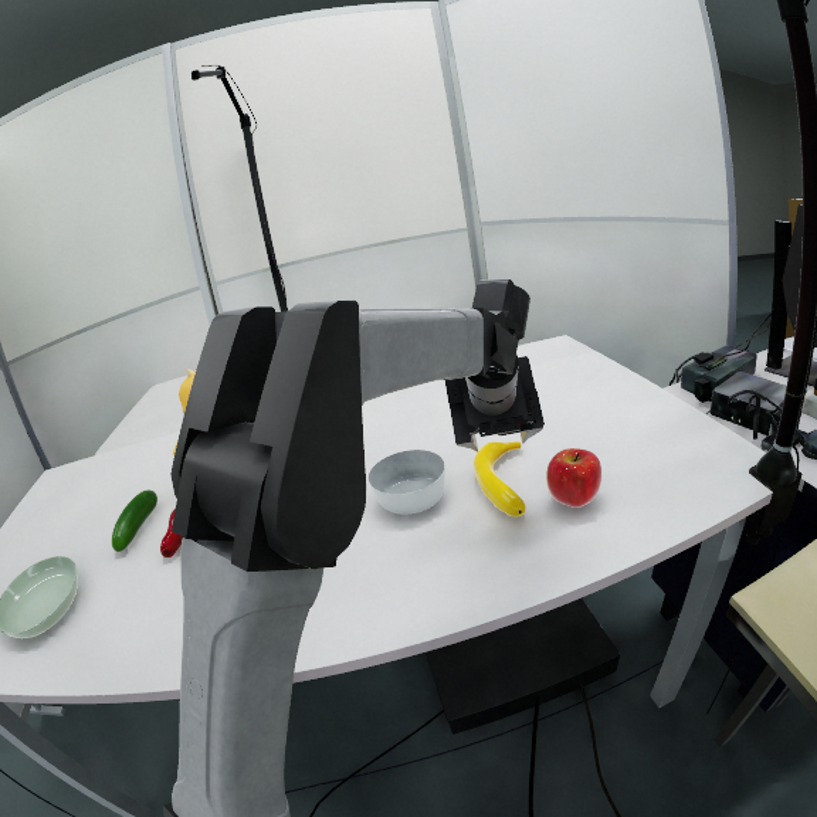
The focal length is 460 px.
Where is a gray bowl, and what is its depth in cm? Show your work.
Location: (402, 477)
Edge pixels: (373, 491), (445, 473)
Size in pixels = sqrt((445 - 373)^2 + (491 - 473)^2) = 74 px
Physical size ≈ 10.8 cm
Depth = focal length * physical size / size in pixels = 460 * 10.8 / 74 = 67.1 cm
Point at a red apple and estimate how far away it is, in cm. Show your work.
Location: (565, 471)
Edge pixels: (573, 448), (573, 507)
Size in pixels = 507 - 448 = 59 px
Physical size ≈ 8.2 cm
Depth = focal length * physical size / size in pixels = 460 * 8.2 / 59 = 63.9 cm
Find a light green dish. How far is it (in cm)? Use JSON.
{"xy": [19, 614], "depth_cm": 49.2}
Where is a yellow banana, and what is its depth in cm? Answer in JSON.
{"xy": [484, 470], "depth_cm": 67.5}
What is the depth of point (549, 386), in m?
0.984
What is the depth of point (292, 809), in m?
0.798
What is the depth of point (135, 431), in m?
1.144
